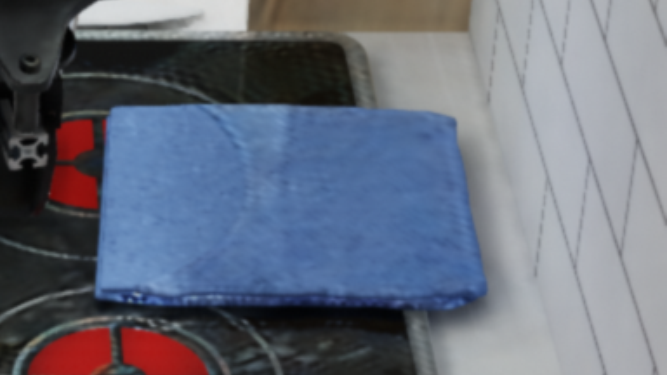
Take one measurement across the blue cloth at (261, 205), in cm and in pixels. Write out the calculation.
Physical size ~ 11.1 cm
Opposite edges: (100, 203), (470, 209)
Size in pixels = sqrt((470 - 100)**2 + (209 - 203)**2) = 370 px
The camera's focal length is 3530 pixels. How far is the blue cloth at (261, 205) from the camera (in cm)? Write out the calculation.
Depth = focal length * physical size / size in pixels = 3530 * 11.1 / 370 = 105.9 cm
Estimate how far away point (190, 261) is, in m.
1.033
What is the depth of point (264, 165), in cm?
107.7
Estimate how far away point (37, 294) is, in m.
1.024
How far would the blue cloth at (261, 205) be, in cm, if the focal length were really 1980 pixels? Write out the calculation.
Depth = focal length * physical size / size in pixels = 1980 * 11.1 / 370 = 59.4 cm
